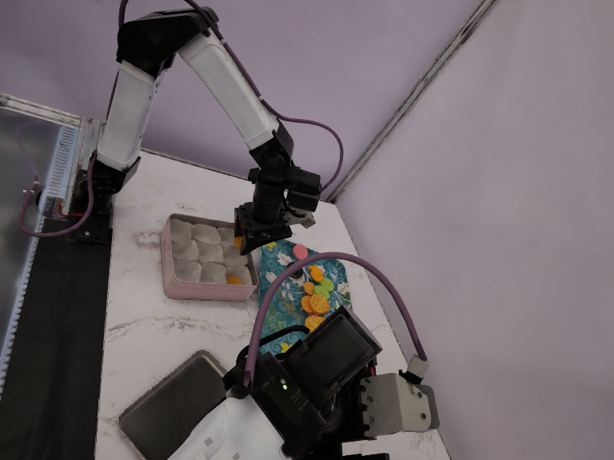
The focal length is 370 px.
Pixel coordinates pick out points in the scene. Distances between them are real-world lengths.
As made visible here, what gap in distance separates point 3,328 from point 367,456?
0.534m

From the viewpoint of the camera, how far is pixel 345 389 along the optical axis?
0.388 meters

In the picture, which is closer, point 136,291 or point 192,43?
point 192,43

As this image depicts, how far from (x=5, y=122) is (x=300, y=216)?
670 mm

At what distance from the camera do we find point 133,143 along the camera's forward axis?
2.092 feet

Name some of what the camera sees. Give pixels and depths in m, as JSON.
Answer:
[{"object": "paper cup", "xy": [205, 234], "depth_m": 0.868}, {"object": "pink box", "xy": [207, 294], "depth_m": 0.744}]

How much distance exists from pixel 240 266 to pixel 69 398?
0.386 metres

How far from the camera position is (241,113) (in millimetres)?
589

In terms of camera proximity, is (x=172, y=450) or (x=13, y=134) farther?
(x=13, y=134)

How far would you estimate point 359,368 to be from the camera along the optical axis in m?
0.347

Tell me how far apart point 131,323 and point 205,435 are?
495 mm

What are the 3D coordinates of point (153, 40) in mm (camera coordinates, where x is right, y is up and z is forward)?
(-213, 263, 513)

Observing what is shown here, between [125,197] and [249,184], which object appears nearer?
[125,197]

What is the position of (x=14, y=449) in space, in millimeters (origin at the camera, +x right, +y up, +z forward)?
(-362, -272, 458)

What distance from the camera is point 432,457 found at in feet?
2.610

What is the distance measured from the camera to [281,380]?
0.285 meters

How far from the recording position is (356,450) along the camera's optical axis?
71.1 centimetres

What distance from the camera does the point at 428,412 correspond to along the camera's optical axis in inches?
14.72
